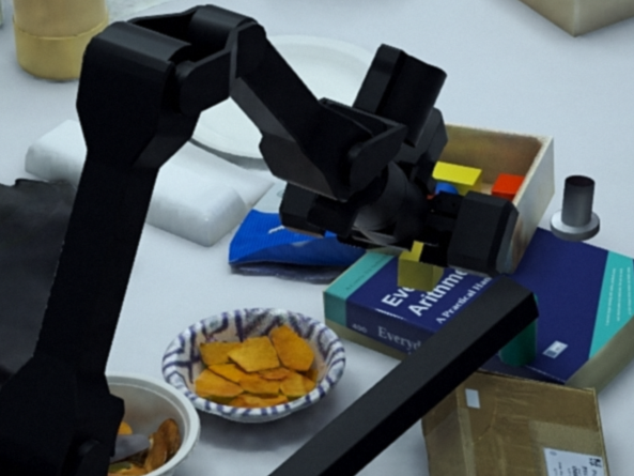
Depth-wise, of the spot at x=43, y=328 and the spot at x=539, y=107, the nearer is the spot at x=43, y=328.
The z-distance from the camera to the spot at x=272, y=389 is 8 ft.
The camera depth at the spot at x=340, y=68 is 10 ft.
Looking through the camera, the spot at x=72, y=1 is about 9 ft away.
Measured in 3D, the distance from the spot at x=385, y=320 to the spot at x=43, y=328 is 2 ft.
